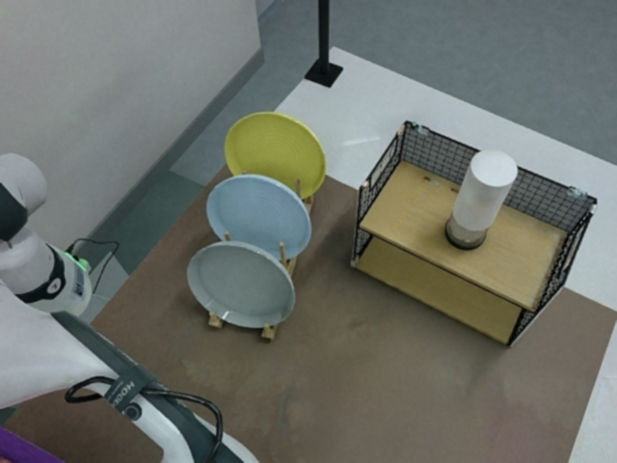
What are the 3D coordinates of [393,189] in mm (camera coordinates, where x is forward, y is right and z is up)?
(920, 145, 71)

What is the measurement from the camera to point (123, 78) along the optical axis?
66.50 inches

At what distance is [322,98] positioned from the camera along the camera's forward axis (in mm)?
1249

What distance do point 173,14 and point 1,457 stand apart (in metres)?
1.424

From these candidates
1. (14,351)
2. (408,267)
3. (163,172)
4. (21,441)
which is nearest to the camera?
(14,351)

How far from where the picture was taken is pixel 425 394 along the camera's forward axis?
2.943 ft

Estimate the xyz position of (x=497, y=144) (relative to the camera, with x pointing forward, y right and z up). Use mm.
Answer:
(1167, 408, 188)

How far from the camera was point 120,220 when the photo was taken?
1.971 m

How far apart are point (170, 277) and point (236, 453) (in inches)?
24.04

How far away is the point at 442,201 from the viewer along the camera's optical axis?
2.969ft

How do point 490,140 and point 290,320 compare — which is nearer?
point 290,320

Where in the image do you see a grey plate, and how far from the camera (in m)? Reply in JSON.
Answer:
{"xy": [225, 272], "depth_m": 0.896}

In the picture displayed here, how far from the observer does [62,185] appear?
1.657 m

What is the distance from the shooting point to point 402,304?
3.218ft

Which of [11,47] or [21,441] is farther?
[11,47]

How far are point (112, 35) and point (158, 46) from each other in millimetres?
213

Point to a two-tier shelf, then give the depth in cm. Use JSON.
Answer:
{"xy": [527, 225], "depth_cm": 87.7}

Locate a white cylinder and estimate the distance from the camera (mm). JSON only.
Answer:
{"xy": [489, 172], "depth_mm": 713}

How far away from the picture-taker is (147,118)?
1.876 meters

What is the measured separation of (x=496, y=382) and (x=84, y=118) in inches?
53.05
